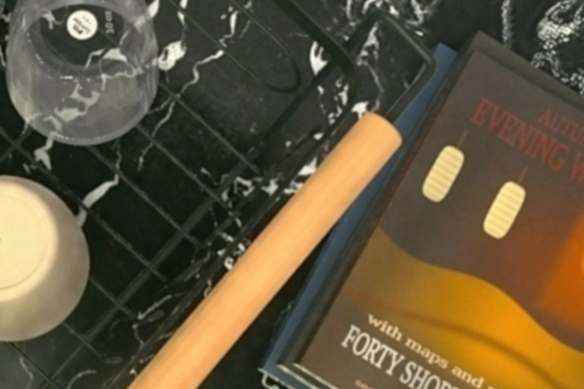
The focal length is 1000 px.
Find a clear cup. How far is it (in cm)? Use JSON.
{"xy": [57, 44], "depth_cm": 46.9}
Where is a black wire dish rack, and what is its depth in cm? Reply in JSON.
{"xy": [209, 339], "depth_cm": 35.8}
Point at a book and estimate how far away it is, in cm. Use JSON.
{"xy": [540, 205], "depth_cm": 53.7}
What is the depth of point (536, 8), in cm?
62.6
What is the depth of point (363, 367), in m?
0.51
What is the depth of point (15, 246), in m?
0.42
